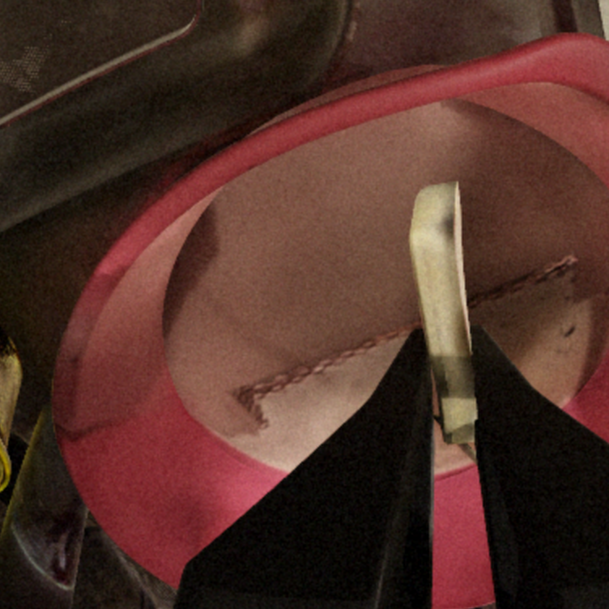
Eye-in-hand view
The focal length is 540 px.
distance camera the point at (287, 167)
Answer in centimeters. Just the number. 22.1
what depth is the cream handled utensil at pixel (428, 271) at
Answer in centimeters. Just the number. 8.1
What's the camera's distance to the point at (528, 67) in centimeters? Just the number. 12.1
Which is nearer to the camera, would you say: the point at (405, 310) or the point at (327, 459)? point at (327, 459)
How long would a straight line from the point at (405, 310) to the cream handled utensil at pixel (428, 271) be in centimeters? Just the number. 19.1
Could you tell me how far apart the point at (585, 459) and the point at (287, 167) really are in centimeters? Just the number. 18.7
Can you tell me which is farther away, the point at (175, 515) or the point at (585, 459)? point at (175, 515)
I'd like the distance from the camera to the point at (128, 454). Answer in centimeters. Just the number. 23.4
